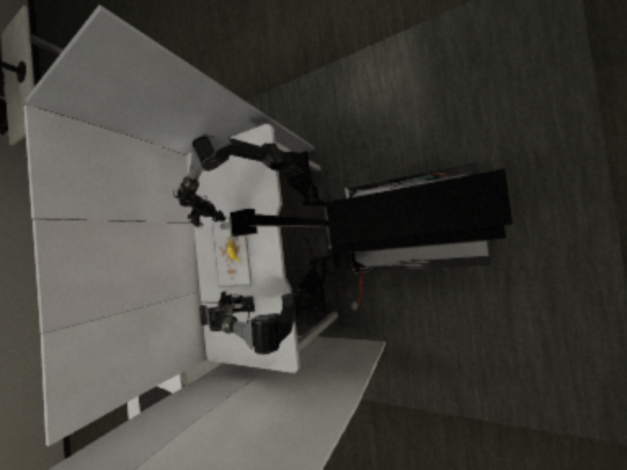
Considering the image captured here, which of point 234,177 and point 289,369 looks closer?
point 289,369

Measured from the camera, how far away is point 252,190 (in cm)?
130.2

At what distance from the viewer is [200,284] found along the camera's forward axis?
147.1 cm

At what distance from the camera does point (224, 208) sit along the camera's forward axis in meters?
1.38

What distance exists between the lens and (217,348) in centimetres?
142.3

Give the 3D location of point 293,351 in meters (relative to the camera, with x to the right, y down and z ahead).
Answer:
(-0.095, 0.545, 1.223)

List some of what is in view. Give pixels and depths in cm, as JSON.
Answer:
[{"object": "white cutting board", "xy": [231, 270], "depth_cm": 135.8}]

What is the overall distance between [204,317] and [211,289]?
463 mm

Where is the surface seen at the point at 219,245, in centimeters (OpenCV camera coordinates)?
(-50.3, 5.7, 138.7)

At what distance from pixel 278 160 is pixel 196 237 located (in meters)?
0.77

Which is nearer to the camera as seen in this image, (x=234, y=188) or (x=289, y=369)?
(x=289, y=369)

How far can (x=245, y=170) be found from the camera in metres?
1.32

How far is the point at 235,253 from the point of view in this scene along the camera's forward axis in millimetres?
1341

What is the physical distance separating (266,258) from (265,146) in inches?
21.03

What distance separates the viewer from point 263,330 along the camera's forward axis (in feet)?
2.36

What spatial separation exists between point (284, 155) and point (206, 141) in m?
0.33

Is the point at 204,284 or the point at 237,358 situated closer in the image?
the point at 237,358

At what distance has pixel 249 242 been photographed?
131.8 centimetres
